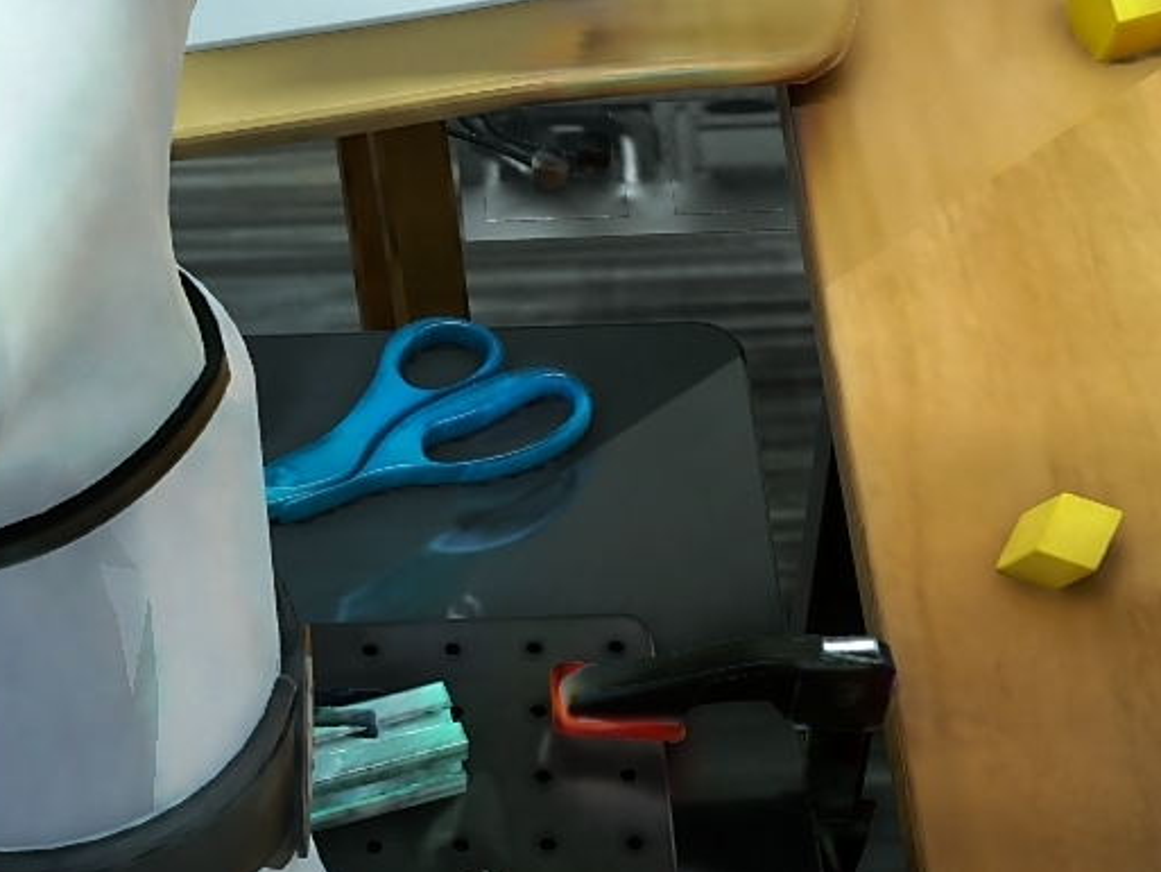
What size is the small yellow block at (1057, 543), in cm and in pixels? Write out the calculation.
Actual size ≈ 3.2 cm
Edge pixels: (1037, 586), (1080, 498)
Size in the image = √((1080 - 1037)² + (586 - 498)²) = 98 px
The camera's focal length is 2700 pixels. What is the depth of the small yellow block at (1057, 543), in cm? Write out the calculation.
Distance = focal length × actual size / size in the image = 2700 × 3.2 / 98 = 88.2 cm
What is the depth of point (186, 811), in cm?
56.9
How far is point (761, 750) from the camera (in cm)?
83.0
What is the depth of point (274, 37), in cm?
99.4
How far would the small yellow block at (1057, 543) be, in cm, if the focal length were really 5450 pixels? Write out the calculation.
Distance = focal length × actual size / size in the image = 5450 × 3.2 / 98 = 178.0 cm
